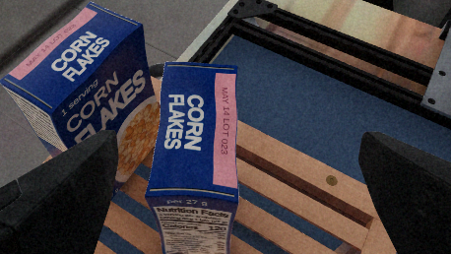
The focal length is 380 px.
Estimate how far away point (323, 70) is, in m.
0.558
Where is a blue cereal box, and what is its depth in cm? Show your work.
Location: (199, 173)
Edges: (152, 161), (236, 166)
Apparent span = √((236 - 152)² + (166 - 161)²) = 84 px
Real span ≈ 3.6 cm
Depth = focal length × real span / apparent span = 380 × 3.6 / 84 = 16.3 cm
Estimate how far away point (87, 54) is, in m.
0.204
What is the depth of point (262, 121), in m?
0.518
